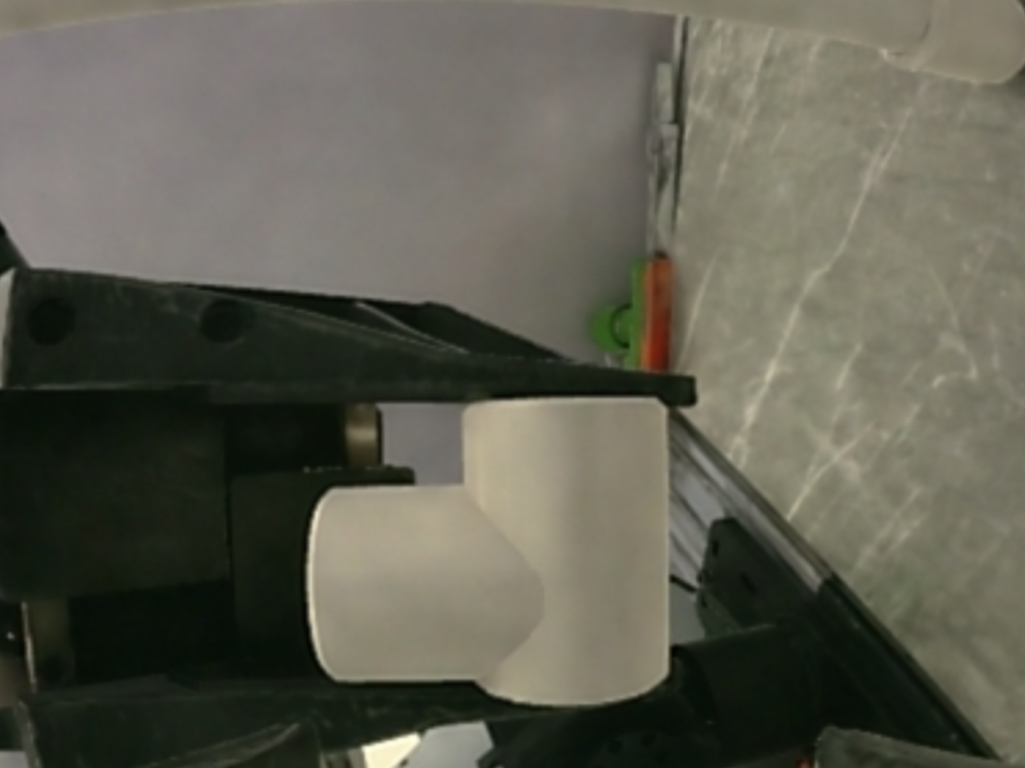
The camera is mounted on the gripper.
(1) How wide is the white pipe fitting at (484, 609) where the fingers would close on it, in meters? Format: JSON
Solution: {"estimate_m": 0.056}
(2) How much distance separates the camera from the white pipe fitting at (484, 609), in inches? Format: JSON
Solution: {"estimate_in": 4.8}
